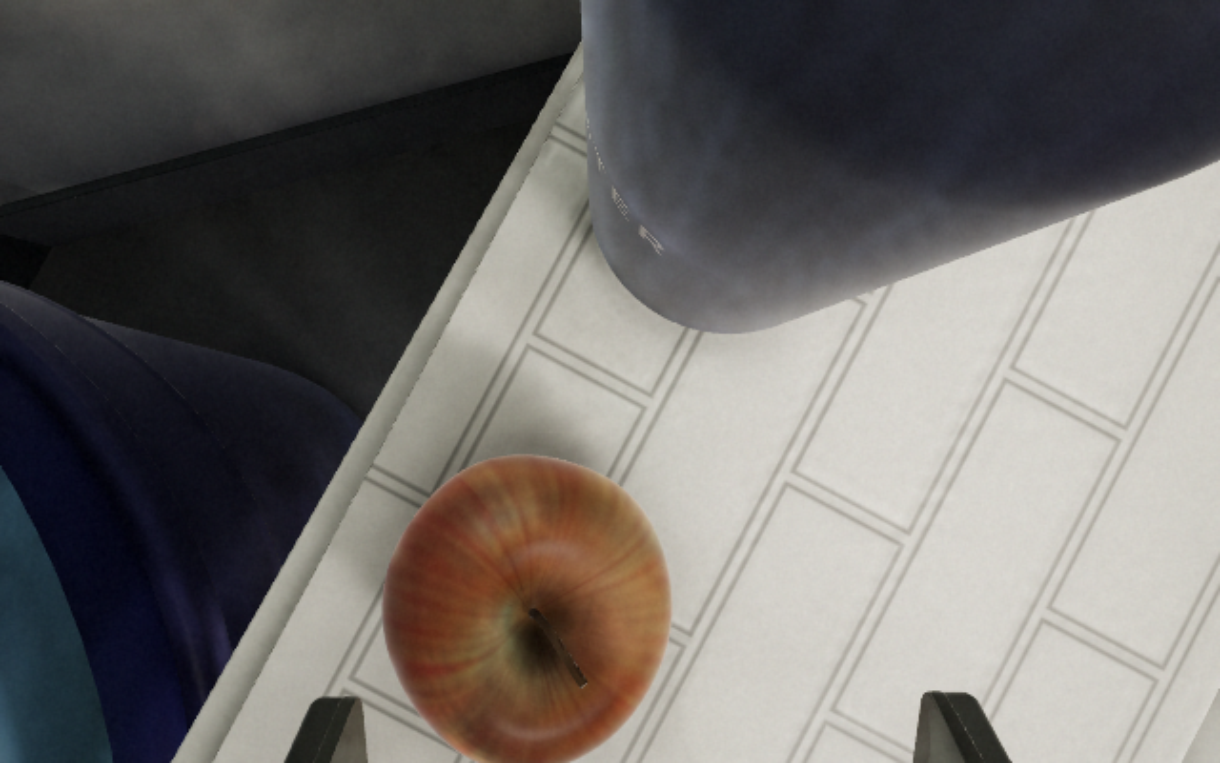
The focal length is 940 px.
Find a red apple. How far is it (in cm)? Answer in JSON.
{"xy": [508, 643], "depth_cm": 18.6}
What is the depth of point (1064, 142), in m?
0.065
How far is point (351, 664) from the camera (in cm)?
23.9
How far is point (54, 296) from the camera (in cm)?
111.2
